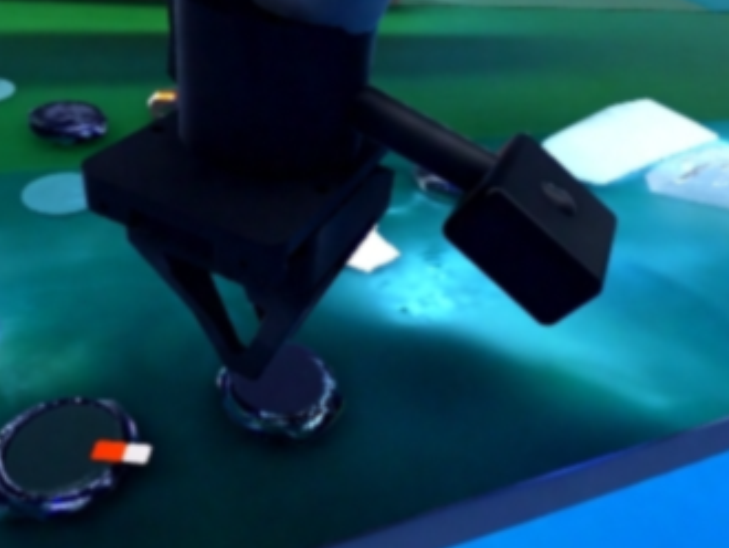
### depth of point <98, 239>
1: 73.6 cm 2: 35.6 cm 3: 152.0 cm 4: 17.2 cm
2

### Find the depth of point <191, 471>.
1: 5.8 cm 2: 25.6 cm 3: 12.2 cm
2

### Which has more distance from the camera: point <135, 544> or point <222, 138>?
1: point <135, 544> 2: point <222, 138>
1

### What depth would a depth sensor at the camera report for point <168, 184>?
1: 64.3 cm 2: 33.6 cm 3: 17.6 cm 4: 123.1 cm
3

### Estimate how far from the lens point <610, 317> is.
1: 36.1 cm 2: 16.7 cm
1

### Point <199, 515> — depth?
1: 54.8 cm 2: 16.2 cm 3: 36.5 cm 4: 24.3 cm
4

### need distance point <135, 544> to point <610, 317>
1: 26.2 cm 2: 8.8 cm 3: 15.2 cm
1

